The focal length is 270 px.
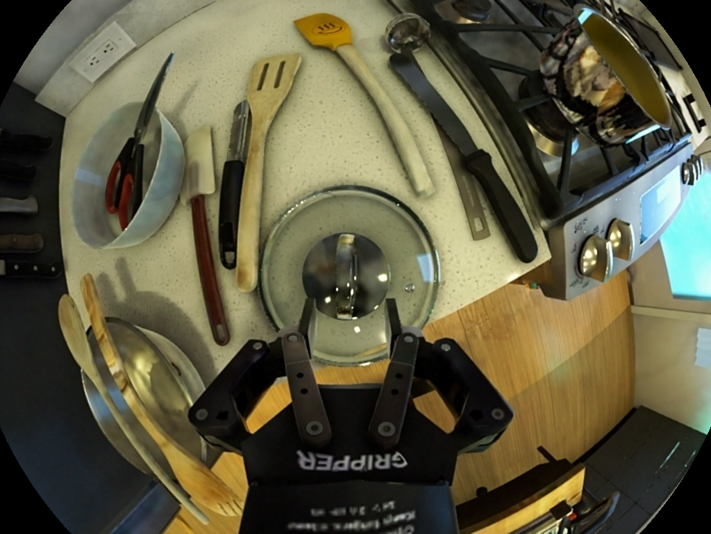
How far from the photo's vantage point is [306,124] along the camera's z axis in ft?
0.86

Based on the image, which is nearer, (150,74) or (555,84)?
(555,84)

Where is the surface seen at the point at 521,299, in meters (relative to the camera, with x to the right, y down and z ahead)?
(0.831, 0.162, 1.165)

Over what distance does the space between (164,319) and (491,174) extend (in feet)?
1.31

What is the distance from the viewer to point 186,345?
0.26 m

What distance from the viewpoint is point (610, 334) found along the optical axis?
3.757 ft

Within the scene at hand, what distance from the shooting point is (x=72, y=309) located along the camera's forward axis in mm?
174

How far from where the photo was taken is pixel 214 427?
83mm

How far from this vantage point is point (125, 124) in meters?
0.22

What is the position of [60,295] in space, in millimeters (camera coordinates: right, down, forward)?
(-473, 45, 240)

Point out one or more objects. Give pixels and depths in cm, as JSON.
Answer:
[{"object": "black handled utensil", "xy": [523, 243], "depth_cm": 24.2}, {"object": "spatula", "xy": [340, 38], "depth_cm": 24.6}, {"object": "slotted wooden turner", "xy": [266, 106], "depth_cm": 24.4}, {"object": "wooden fork", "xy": [194, 474], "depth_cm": 17.3}, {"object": "pot", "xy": [596, 94], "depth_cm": 15.0}, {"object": "wooden spoon", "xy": [73, 338], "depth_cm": 17.5}]

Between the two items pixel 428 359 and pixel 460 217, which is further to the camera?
pixel 460 217

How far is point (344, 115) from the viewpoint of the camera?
263 millimetres

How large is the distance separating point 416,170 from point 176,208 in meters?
0.27

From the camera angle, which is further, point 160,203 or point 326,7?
point 326,7

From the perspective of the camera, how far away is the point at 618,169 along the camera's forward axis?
22.4 cm

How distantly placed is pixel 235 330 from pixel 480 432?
247mm

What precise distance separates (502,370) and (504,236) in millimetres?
1211
